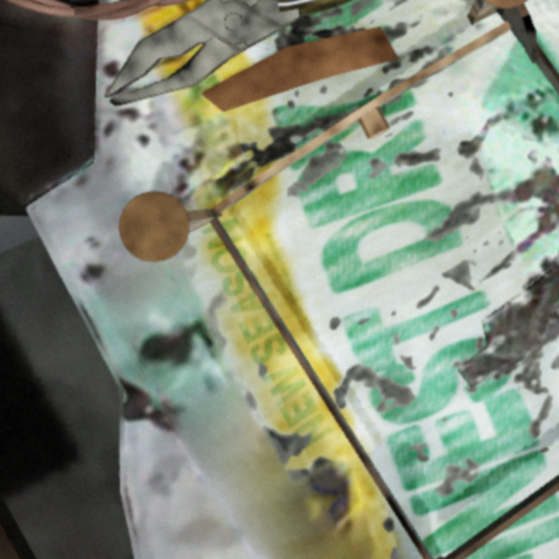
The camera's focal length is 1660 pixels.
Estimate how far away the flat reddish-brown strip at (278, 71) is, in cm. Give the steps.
Actual span ≈ 9.7 cm
Opposite edges: (201, 95), (388, 39)
Span in the image = √((388 − 201)² + (95 − 39)²) = 195 px
Distance from the camera = focal length × actual span ÷ span in the image = 1660 × 9.7 ÷ 195 = 82.6 cm
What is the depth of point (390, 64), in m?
0.832
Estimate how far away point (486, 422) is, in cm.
81.6
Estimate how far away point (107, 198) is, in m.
0.829
